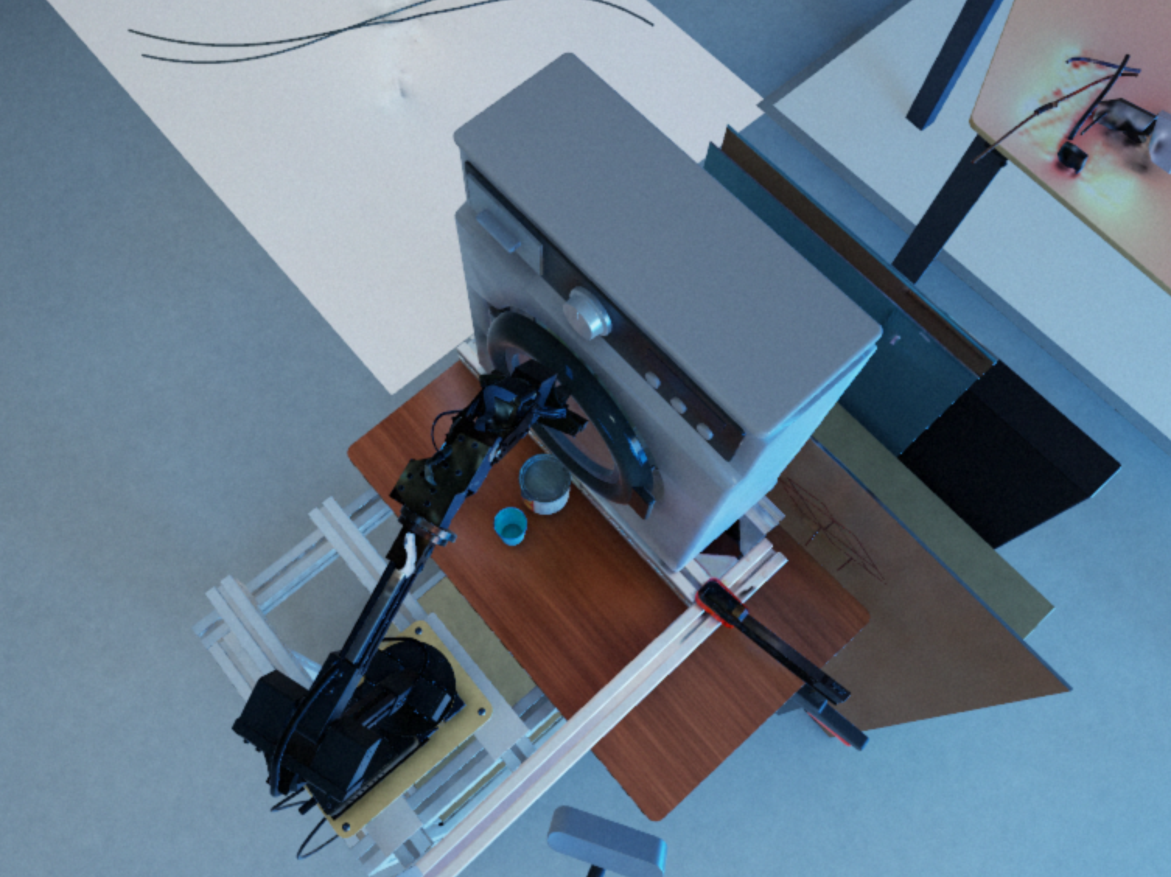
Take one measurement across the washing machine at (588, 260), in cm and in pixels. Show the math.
True size ~ 41.9 cm
Opposite edges: (457, 129), (789, 461)
Size in the image = sqrt((789 - 457)**2 + (461 - 129)**2) = 470 px
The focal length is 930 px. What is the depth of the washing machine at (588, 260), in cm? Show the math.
Depth = focal length * true size / size in the image = 930 * 41.9 / 470 = 82.9 cm
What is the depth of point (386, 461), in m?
1.232
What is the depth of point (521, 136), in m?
0.817
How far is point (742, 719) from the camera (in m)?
1.107
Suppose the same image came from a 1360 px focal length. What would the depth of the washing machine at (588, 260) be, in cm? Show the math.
Depth = focal length * true size / size in the image = 1360 * 41.9 / 470 = 121.2 cm
